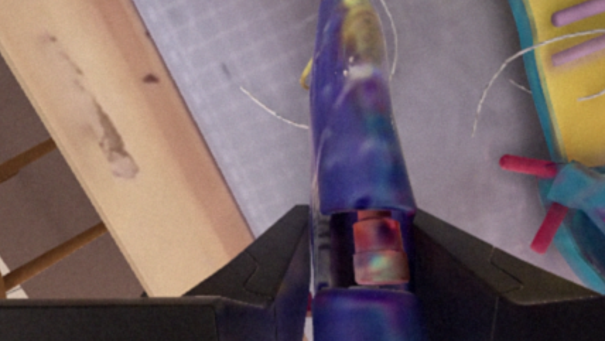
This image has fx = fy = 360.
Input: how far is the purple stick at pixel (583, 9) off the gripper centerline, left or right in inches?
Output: right by 3.3
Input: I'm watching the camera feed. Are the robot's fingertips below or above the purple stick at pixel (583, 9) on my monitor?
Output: below
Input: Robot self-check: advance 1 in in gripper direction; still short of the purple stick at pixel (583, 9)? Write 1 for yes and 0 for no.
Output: 1
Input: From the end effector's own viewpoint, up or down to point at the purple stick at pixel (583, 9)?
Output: up
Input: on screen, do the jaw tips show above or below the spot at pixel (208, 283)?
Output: above
